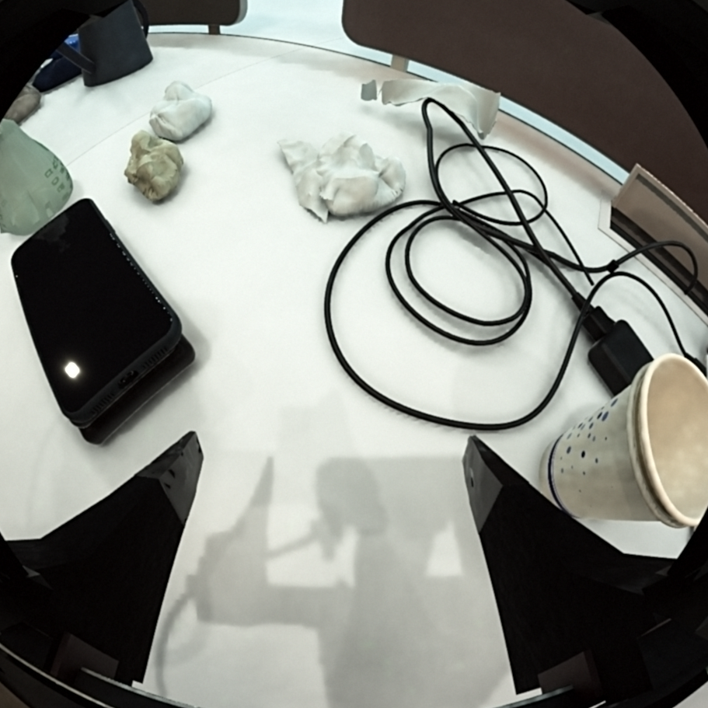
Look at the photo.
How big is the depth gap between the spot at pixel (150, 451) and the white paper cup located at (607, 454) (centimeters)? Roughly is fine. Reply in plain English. The additional distance from the camera to the spot at pixel (150, 451), beyond the white paper cup located at (607, 454), is 4cm.
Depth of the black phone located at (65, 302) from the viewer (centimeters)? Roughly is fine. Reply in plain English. In camera coordinates, the black phone located at (65, 302) has a depth of 16cm.
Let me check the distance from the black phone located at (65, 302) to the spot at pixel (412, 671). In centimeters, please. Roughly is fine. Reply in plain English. The direct distance between the black phone located at (65, 302) and the spot at pixel (412, 671) works out to 28cm.
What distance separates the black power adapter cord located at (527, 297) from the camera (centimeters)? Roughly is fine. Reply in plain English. The black power adapter cord located at (527, 297) lies at roughly 22cm from the camera.
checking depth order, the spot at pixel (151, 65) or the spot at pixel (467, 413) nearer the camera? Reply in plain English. Of the spot at pixel (151, 65) and the spot at pixel (467, 413), the lower depth value goes to the spot at pixel (467, 413).
